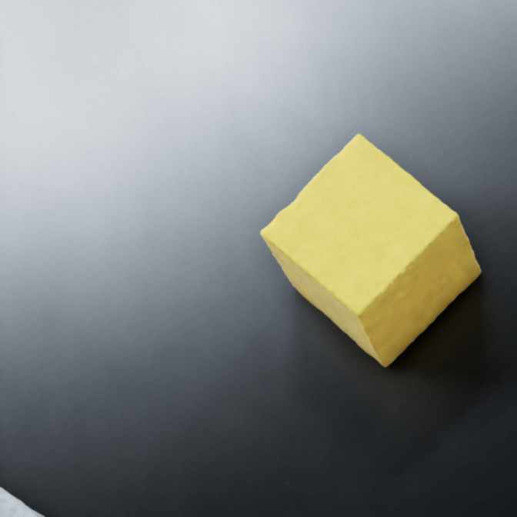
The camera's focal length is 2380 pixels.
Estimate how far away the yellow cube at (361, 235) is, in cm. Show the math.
Actual size ≈ 4.7 cm
Endpoints: (308, 183), (439, 313)
Apparent size = √((439 − 308)² + (313 − 183)²) = 185 px
Distance from the camera = focal length × actual size ÷ apparent size = 2380 × 4.7 ÷ 185 = 60.5 cm
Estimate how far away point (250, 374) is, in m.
0.602
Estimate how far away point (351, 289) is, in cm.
56.7
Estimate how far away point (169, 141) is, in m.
0.637
